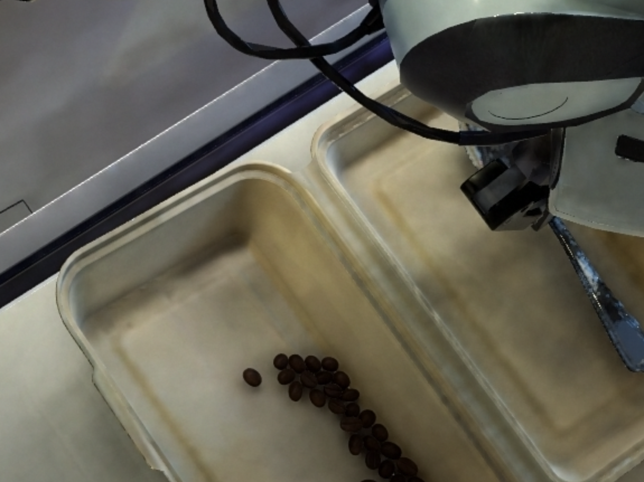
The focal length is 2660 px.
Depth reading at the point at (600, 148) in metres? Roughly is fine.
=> 1.1
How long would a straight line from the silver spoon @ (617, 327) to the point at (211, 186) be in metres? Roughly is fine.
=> 0.2
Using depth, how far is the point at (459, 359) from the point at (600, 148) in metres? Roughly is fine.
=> 0.2
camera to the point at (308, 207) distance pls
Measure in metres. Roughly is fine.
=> 1.3
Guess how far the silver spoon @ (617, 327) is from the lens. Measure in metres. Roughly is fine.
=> 1.3
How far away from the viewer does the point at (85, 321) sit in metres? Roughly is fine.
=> 1.3
